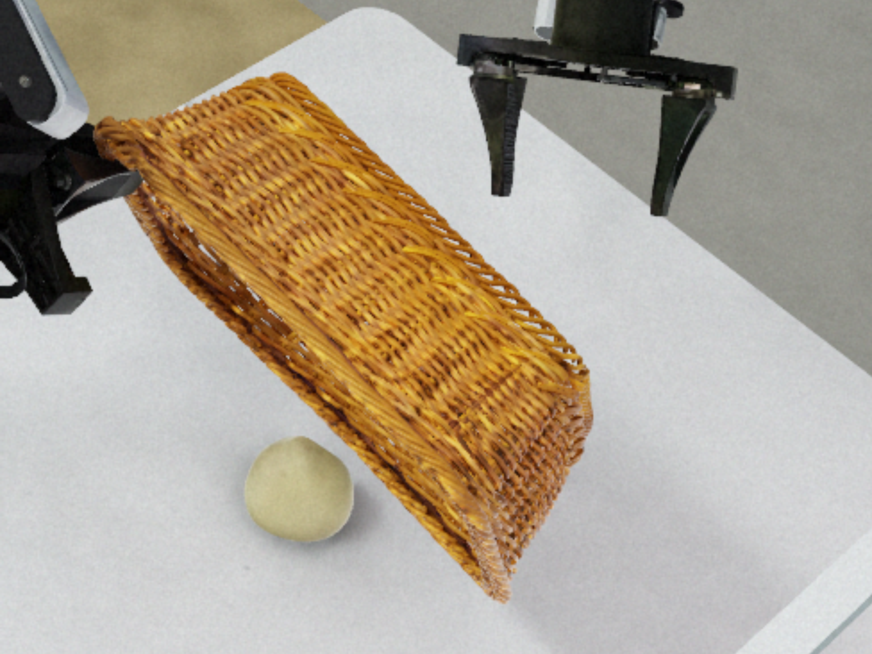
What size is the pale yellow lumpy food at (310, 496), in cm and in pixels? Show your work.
Real size ≈ 6.1 cm
Edge pixels: (250, 466), (349, 516)
Size in pixels = √((349 - 250)² + (516 - 466)²) = 111 px
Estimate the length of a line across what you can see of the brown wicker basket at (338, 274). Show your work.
Real size ≈ 27.1 cm
Edge pixels: (177, 109), (557, 497)
Size in pixels = √((557 - 177)² + (497 - 109)²) = 543 px
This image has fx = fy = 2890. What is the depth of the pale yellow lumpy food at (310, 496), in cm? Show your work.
Depth = focal length · real size / size in pixels = 2890 · 6.1 / 111 = 158.8 cm
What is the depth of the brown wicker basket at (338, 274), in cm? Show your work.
Depth = focal length · real size / size in pixels = 2890 · 27.1 / 543 = 144.2 cm
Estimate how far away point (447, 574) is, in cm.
160.7
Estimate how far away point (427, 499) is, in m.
1.533
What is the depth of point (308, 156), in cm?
143.4
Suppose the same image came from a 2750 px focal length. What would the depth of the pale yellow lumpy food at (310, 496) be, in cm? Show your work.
Depth = focal length · real size / size in pixels = 2750 · 6.1 / 111 = 151.1 cm
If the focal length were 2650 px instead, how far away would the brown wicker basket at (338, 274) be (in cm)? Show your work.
Depth = focal length · real size / size in pixels = 2650 · 27.1 / 543 = 132.3 cm
